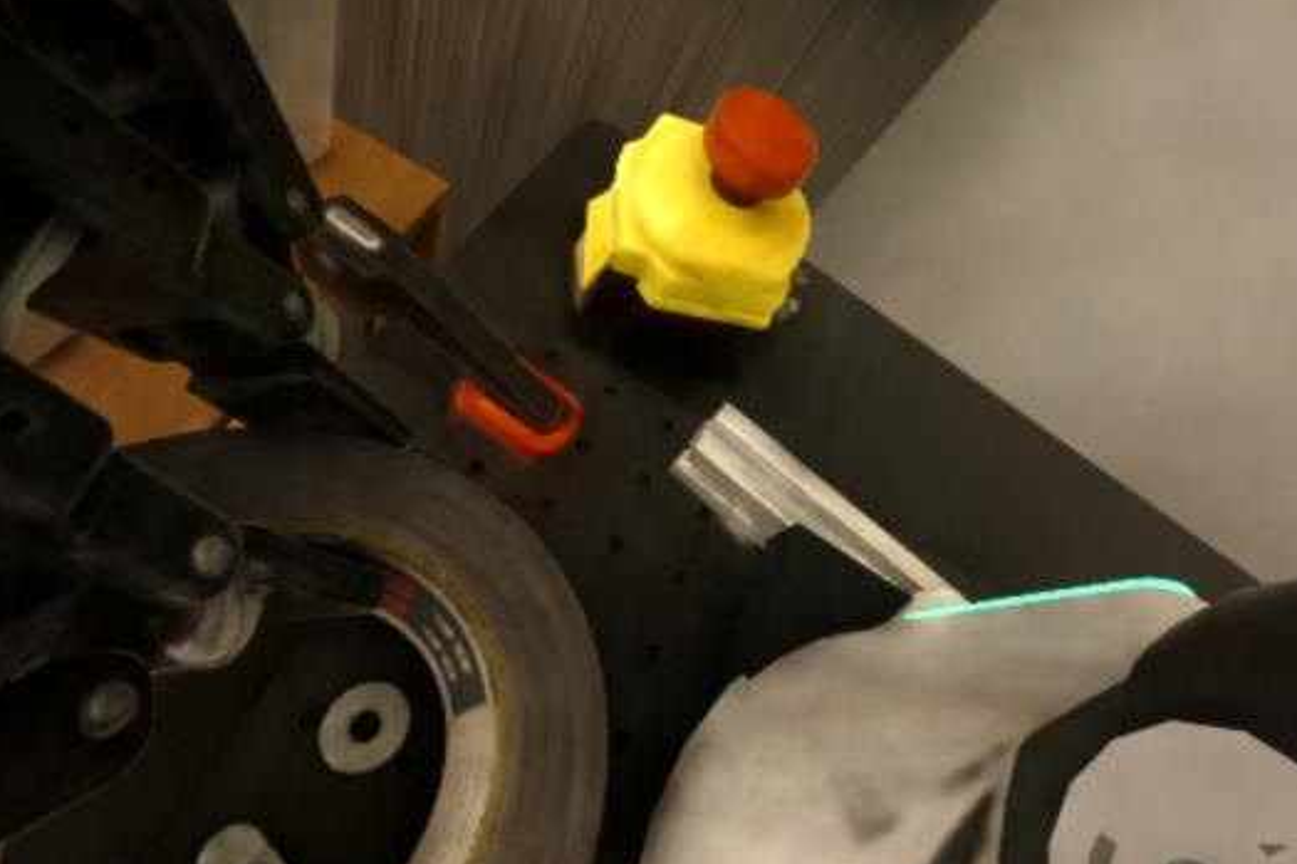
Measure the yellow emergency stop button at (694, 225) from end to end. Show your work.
Real size: about 9.4 cm
Endpoints: (686, 361), (701, 126)
Apparent size = sqrt((701 - 686)^2 + (361 - 126)^2) = 235 px
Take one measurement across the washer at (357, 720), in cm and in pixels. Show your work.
Real size: about 1.9 cm
Endpoints: (336, 699), (391, 754)
Apparent size = sqrt((391 - 336)^2 + (754 - 699)^2) = 78 px
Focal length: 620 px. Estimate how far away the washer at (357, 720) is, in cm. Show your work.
Distance = focal length * real size / apparent size = 620 * 1.9 / 78 = 15.1 cm
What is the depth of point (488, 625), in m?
0.122
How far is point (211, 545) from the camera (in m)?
0.081
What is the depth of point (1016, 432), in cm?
36.3
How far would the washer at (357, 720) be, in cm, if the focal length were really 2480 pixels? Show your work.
Distance = focal length * real size / apparent size = 2480 * 1.9 / 78 = 60.4 cm
